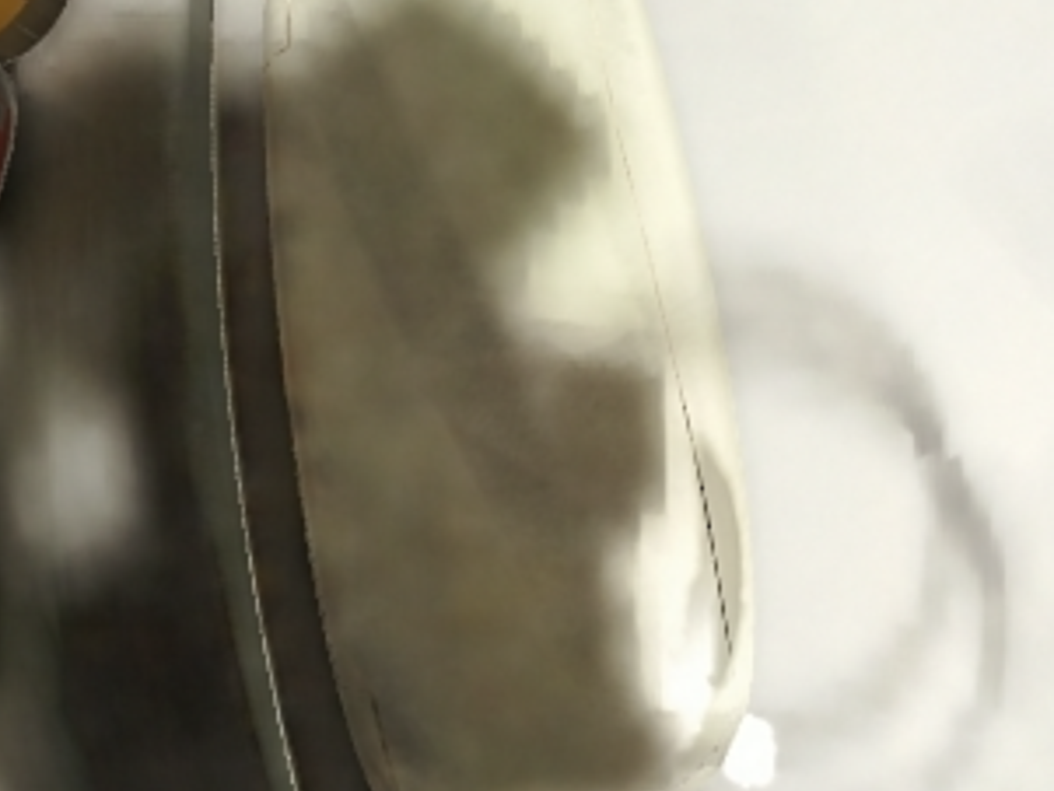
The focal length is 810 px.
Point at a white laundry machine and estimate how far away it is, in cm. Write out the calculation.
Pixel: (446, 334)
Edges: (287, 393), (720, 326)
Size in the image = √((720 - 287)² + (393 - 326)²) = 438 px
True size ≈ 12.6 cm
Depth = focal length · true size / size in the image = 810 · 12.6 / 438 = 23.3 cm
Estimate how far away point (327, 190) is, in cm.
21.8
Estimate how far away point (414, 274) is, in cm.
22.0
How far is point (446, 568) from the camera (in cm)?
22.5
